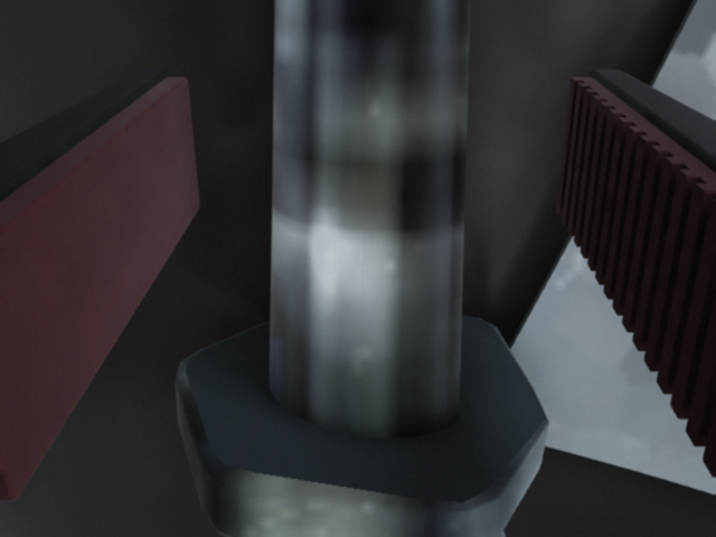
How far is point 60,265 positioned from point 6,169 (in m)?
0.010

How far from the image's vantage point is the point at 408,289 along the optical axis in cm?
11.0

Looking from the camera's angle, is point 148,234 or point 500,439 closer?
point 148,234

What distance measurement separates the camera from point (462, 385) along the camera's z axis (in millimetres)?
132

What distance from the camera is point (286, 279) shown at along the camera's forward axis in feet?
0.380

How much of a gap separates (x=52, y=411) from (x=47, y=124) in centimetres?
3.4

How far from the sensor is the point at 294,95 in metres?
0.106

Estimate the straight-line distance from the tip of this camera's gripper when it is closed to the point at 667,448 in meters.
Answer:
0.099

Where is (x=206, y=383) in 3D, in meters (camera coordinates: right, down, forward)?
(-0.026, 0.020, 0.131)

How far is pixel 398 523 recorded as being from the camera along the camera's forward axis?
0.338 feet

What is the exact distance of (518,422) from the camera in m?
0.123

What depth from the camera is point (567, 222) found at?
11.5cm

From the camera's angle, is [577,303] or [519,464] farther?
[577,303]

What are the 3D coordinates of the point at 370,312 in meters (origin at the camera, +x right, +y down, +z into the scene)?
(0.002, 0.006, 0.110)

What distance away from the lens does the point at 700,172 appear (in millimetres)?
71

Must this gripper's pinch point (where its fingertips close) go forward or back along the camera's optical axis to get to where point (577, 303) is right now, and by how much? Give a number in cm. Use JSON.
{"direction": "forward", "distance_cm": 2.8}

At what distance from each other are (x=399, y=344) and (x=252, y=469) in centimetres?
2.8

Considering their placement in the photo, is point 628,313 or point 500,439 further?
point 500,439

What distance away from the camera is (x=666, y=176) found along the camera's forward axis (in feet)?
0.246

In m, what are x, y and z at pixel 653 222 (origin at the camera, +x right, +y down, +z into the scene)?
(0.031, -0.005, 0.078)

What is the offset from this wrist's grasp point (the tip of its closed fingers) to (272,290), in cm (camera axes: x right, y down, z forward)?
(-1.7, 2.4, 0.1)

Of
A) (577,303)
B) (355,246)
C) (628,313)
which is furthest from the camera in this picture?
(577,303)

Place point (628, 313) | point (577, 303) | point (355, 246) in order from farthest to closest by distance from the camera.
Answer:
point (577, 303), point (355, 246), point (628, 313)

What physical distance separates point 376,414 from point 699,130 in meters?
0.061

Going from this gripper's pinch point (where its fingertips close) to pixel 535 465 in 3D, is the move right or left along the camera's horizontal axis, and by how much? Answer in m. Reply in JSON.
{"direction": "right", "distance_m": 0.025}

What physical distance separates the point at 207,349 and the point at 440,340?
0.050 metres
